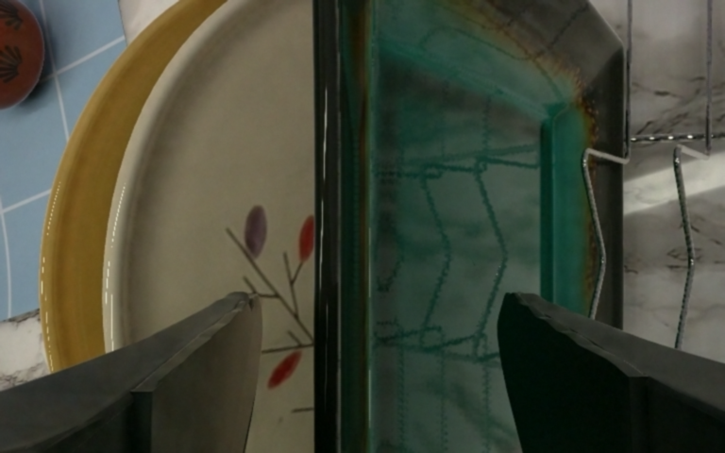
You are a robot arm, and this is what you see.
Q: how far left or right do the fingers have to go to be in line with pixel (67,133)
Reply in plain English.
A: It's 22.1 centimetres to the left.
Q: Is the metal dish rack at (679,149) sitting left or right of the fingertips? Reply in plain English.
A: Right, as far as I can tell.
Q: Sideways distance, fingertips to pixel (75,343)? Reply in plain English.
A: It comes to 7.8 centimetres to the left.
